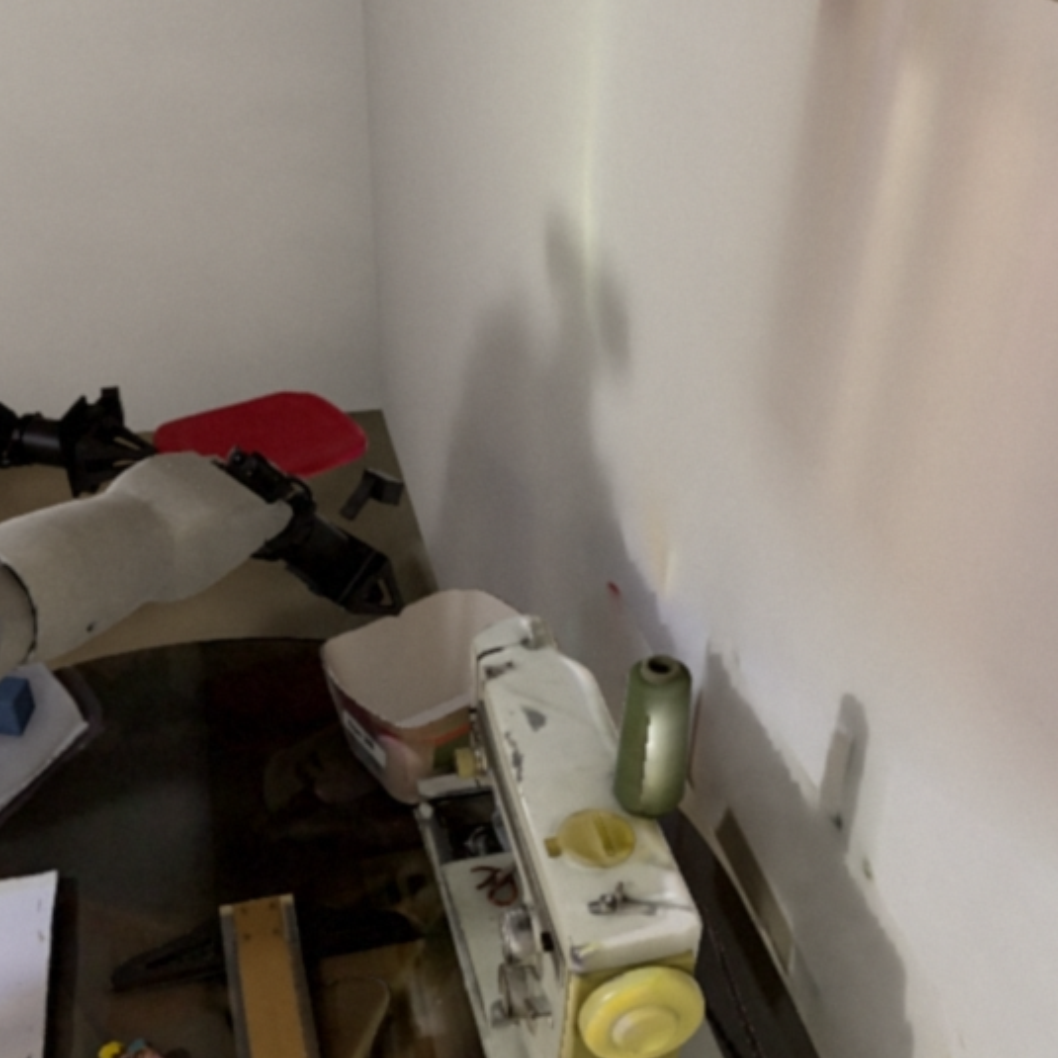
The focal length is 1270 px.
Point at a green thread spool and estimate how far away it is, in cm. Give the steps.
Pixel: (661, 746)
Opposite edges: (619, 732), (688, 736)
Apparent size = √((688 − 619)² + (736 − 732)²) = 69 px
True size ≈ 4.6 cm
Depth = focal length × true size / apparent size = 1270 × 4.6 / 69 = 84.7 cm
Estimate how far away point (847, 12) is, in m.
0.80
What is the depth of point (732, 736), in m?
1.16
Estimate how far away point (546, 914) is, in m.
0.85
